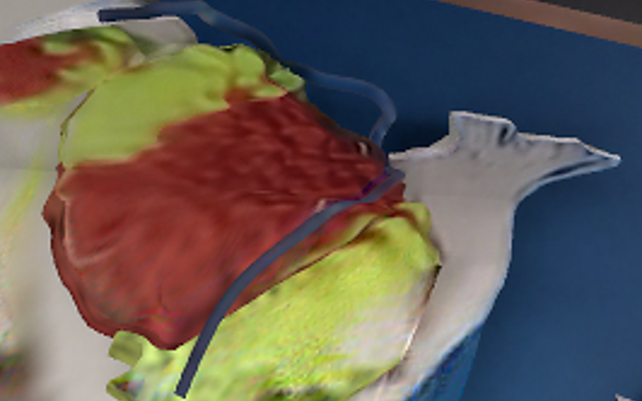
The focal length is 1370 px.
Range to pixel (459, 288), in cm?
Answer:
27.5 cm
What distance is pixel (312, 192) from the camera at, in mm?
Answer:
270 mm
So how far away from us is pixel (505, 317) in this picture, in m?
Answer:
0.282 m
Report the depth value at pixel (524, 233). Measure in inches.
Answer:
11.2 in
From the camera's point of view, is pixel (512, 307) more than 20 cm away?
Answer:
Yes
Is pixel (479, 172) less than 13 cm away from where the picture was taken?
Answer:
No
